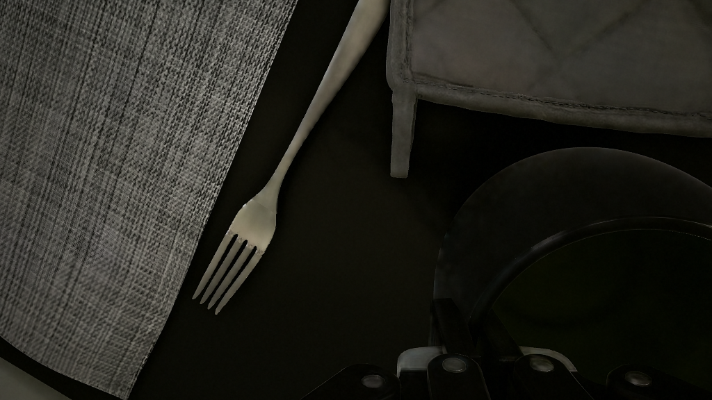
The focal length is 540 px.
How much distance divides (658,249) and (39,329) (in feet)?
1.091

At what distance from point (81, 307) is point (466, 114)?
0.799 ft

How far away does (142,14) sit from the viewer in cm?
27.4

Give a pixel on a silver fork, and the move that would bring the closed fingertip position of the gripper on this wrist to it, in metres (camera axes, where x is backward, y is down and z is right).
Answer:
[366,22], offset (-0.085, -0.121, -0.026)

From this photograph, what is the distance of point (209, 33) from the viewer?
26.9 centimetres

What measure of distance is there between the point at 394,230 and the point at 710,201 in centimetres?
15.3

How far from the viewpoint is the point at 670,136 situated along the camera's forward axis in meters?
0.239

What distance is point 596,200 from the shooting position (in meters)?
0.140

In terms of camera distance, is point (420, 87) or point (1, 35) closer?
point (420, 87)

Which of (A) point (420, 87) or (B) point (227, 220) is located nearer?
(A) point (420, 87)

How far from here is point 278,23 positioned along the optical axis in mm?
262

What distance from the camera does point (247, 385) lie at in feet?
1.026

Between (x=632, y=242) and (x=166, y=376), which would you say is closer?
(x=632, y=242)

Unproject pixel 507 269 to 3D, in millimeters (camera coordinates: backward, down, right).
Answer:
(-138, 18, 38)

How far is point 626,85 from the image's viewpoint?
229 mm

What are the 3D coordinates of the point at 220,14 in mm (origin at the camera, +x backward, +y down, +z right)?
(-266, -91, -66)

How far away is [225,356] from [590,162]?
231 mm

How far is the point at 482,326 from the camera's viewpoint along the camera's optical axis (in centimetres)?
14.2
